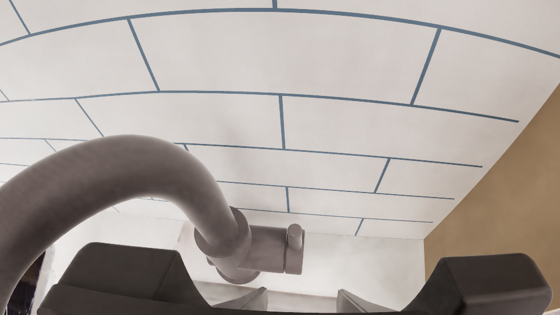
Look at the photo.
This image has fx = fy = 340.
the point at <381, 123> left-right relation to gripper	right
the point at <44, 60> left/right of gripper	left
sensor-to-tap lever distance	193 millimetres
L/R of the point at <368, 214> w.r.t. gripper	right
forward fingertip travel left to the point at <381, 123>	20 millimetres
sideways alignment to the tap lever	left 7 millimetres
